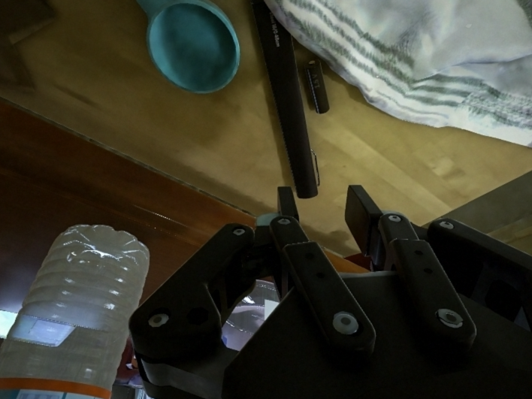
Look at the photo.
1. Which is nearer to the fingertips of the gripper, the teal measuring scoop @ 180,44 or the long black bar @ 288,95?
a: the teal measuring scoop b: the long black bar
b
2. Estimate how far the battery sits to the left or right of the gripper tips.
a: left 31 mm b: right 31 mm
b
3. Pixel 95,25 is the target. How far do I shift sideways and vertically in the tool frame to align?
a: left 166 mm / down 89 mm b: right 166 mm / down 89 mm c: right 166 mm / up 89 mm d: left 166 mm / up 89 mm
d
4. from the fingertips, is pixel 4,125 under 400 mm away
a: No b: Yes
b
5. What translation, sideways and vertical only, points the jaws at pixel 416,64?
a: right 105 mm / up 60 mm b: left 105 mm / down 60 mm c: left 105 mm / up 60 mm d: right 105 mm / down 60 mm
a
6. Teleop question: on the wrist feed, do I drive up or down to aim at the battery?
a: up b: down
a
